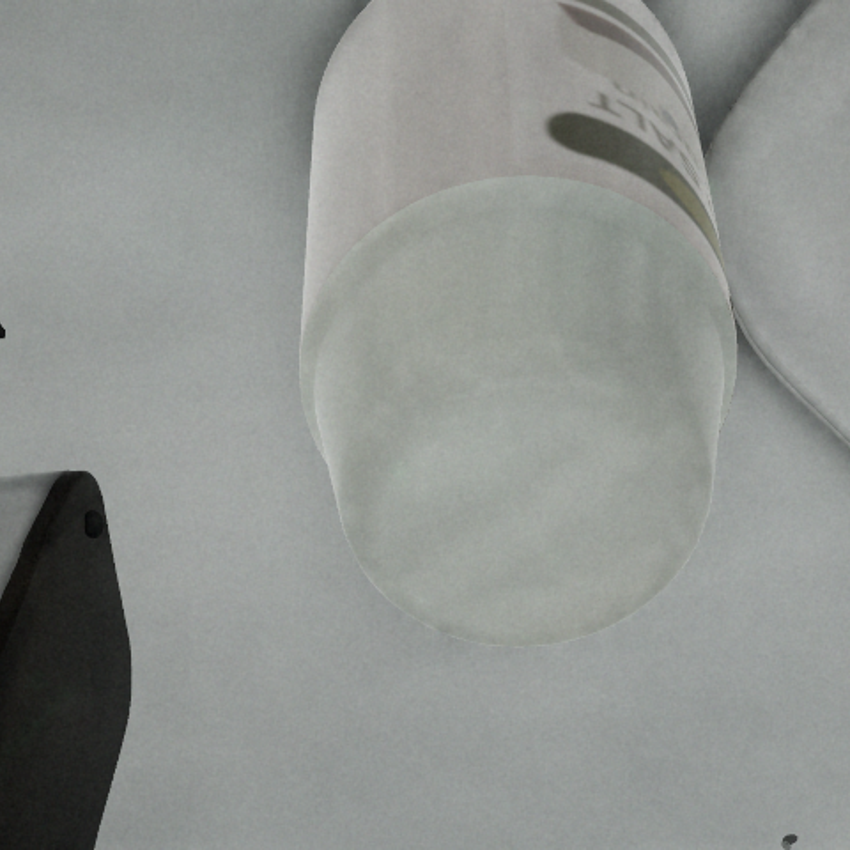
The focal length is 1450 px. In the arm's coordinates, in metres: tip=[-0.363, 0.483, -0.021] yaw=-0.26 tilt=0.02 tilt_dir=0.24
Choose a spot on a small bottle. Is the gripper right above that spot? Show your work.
Small bottle: pixel (411, 62)
Going straight down, the gripper lands at: (552, 492)
Gap right in the picture ≈ -0.010 m
Gap up in the picture ≈ 0.015 m
Picture right, in the arm's axes = (cos(yaw), sin(yaw)) = (cos(-0.26), sin(-0.26)) = (0.966, -0.257)
Picture up, in the arm's axes = (-sin(yaw), cos(yaw)) = (0.257, 0.966)
Move = gap right * picture right + gap up * picture up = -0.010 * (0.966, -0.257) + 0.015 * (0.257, 0.966) = (-0.006, 0.017) m
Goal = tip + move = (-0.363, 0.483) + (-0.006, 0.017) = (-0.369, 0.500) m
Distance to move = sqrt((-0.006)^2 + 0.017^2) = 0.018 m
Lined up (within 0.02 m)? 0.018 < 0.02, so yes
